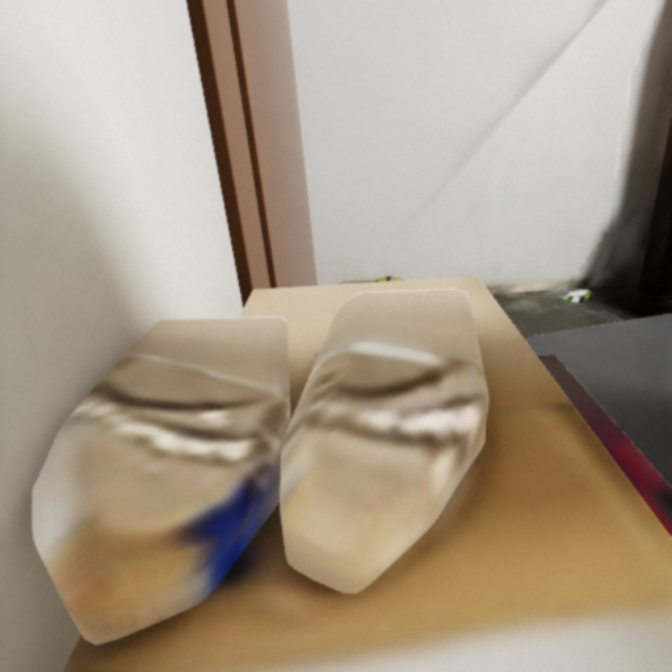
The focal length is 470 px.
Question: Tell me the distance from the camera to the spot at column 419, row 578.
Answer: 159 mm

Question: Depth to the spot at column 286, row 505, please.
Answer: 160 mm

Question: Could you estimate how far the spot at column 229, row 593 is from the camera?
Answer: 161 mm

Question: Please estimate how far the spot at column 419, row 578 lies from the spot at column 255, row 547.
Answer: 61 mm

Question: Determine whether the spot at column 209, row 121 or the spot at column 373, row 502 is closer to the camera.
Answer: the spot at column 373, row 502

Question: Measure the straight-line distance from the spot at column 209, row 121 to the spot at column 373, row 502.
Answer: 364 mm

